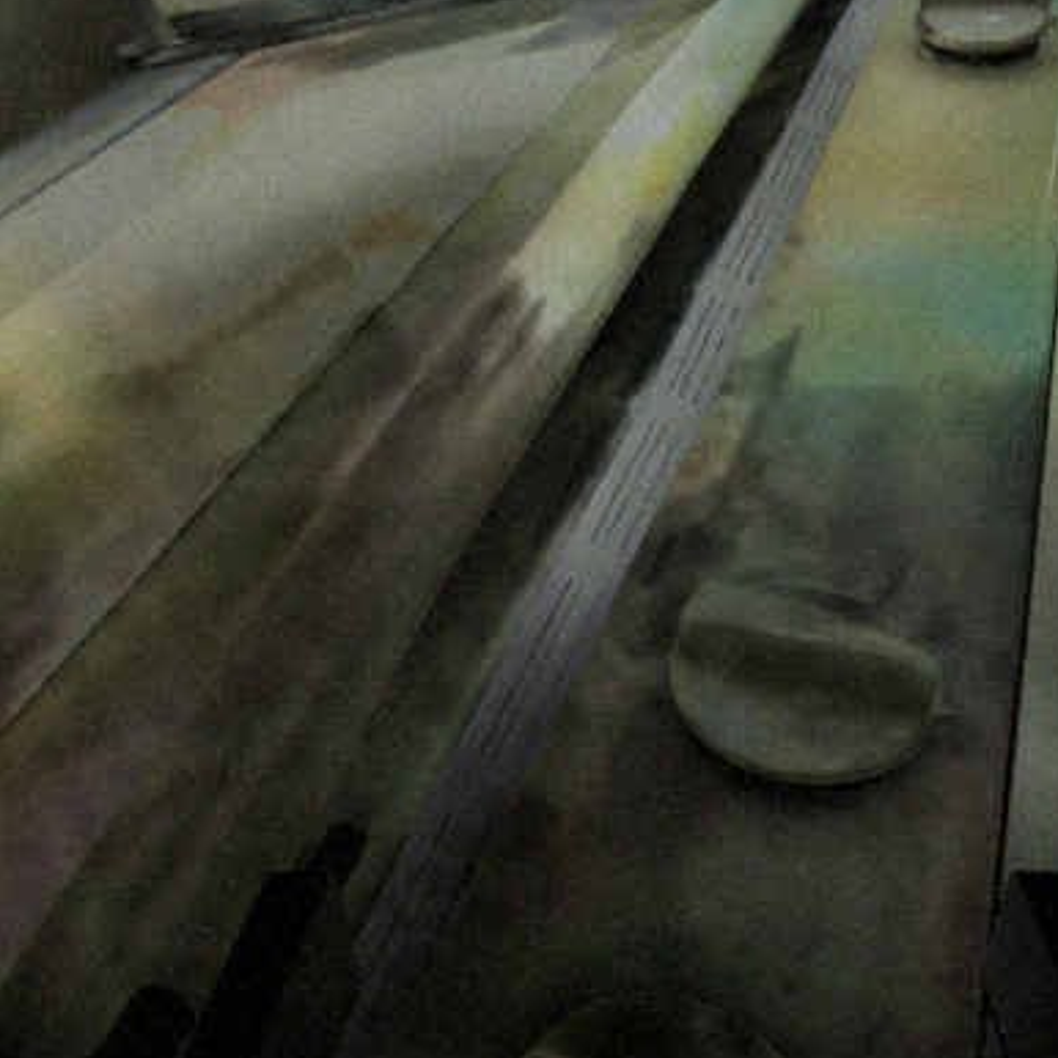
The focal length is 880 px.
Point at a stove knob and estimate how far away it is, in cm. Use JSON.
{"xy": [875, 680], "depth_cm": 16.6}
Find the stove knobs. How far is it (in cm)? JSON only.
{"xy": [979, 26], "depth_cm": 37.8}
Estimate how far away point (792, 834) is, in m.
0.170
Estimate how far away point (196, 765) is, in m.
0.145
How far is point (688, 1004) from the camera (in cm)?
14.4
